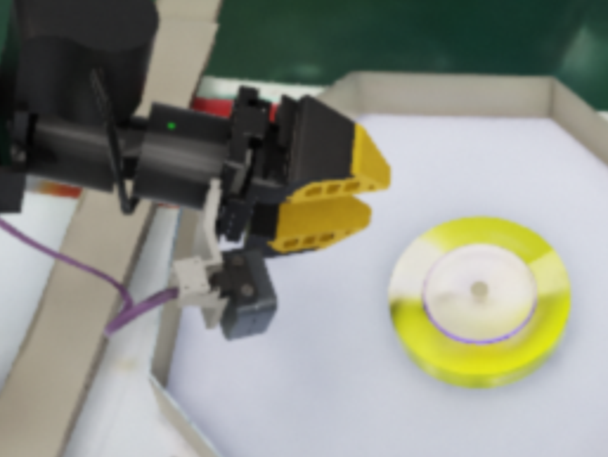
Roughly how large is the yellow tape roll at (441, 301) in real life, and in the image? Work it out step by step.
True size ≈ 12.2 cm
Edges: (388, 301), (569, 301)
Size in the image = 569 − 388 = 181 px
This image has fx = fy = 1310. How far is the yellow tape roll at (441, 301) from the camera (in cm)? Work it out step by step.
Distance = focal length × true size / size in the image = 1310 × 12.2 / 181 = 88.3 cm
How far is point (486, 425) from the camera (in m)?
0.86
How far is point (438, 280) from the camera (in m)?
0.91
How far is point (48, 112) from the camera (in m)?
0.70
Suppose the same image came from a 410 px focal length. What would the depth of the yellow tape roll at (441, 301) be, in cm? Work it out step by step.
Distance = focal length × true size / size in the image = 410 × 12.2 / 181 = 27.6 cm
